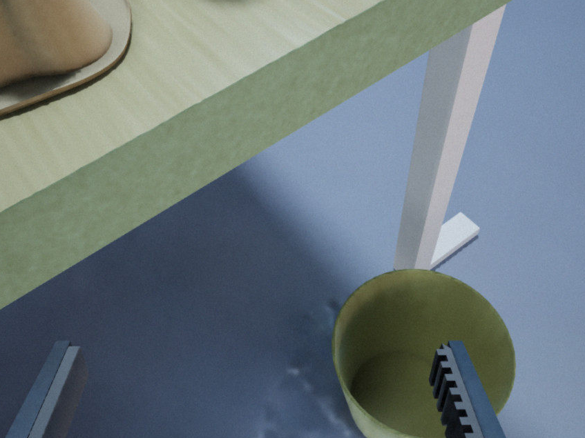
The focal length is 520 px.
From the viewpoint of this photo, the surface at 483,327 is 69.0 centimetres away.
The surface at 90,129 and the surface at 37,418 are 11.5 centimetres apart.
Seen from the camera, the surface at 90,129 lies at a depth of 19.6 centimetres.
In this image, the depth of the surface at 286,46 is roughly 21.3 centimetres.
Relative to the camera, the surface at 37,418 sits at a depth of 11.5 centimetres.
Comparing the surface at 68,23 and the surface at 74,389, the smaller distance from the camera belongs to the surface at 74,389.
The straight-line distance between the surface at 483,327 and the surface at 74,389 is 64.6 centimetres.
